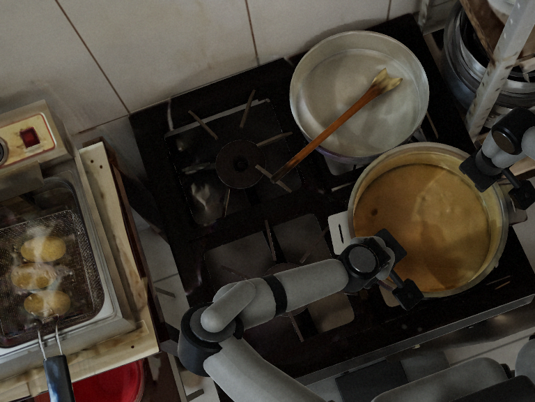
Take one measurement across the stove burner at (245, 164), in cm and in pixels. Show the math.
True size ≈ 11.8 cm
Endpoints: (215, 164), (265, 164)
Size in the image = 265 - 215 = 50 px
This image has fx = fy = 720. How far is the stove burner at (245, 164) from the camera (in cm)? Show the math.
Distance from the camera = focal length · true size / size in the image = 720 · 11.8 / 50 = 169.9 cm
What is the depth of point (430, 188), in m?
1.502
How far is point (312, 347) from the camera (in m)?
1.501
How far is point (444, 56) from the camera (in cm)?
163.8
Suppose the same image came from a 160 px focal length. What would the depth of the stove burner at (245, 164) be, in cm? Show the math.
Distance from the camera = focal length · true size / size in the image = 160 · 11.8 / 50 = 37.8 cm
